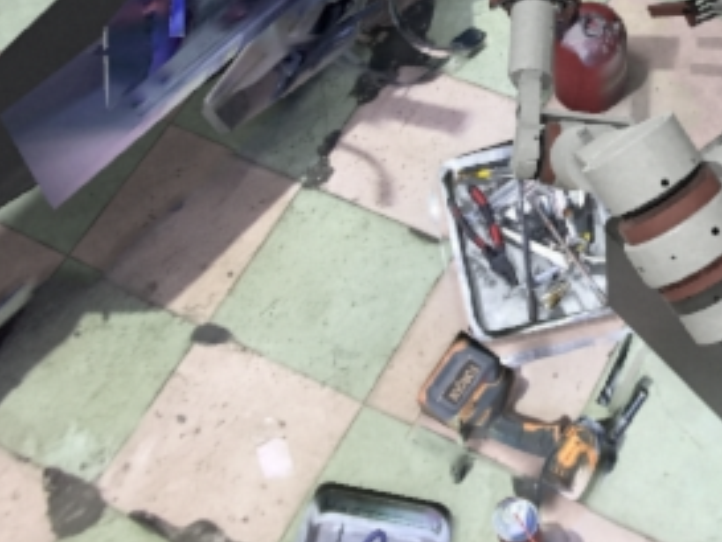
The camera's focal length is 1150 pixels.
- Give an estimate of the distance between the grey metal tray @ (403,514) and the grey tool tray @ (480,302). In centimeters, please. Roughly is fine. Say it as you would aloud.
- thirty-five centimetres
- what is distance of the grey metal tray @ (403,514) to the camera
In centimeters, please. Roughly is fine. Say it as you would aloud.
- one hundred sixty-one centimetres
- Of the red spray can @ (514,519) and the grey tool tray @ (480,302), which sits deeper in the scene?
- the grey tool tray
